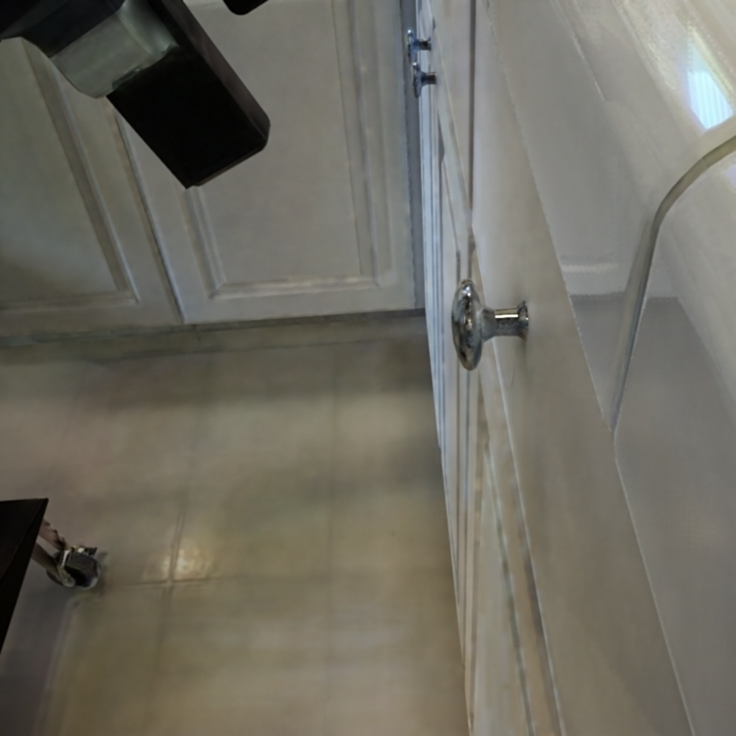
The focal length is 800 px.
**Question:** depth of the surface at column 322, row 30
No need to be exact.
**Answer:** ~0.99 m

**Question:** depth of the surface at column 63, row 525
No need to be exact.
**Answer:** ~1.20 m

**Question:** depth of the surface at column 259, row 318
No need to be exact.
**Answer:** ~1.33 m

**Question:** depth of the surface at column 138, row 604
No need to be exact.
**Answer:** ~1.09 m

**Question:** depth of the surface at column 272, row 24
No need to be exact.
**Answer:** ~0.99 m

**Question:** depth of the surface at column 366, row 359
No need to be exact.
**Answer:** ~1.40 m

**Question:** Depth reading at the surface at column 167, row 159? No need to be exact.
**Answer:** ~0.16 m

